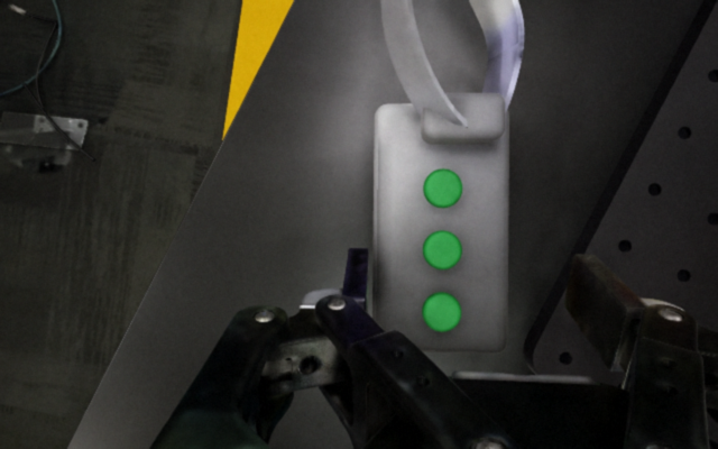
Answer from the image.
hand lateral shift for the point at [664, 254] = 3.2 inches right.
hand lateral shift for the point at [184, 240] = 4.7 inches left.
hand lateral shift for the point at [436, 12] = 0.3 inches left.
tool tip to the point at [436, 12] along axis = 2.6 inches.
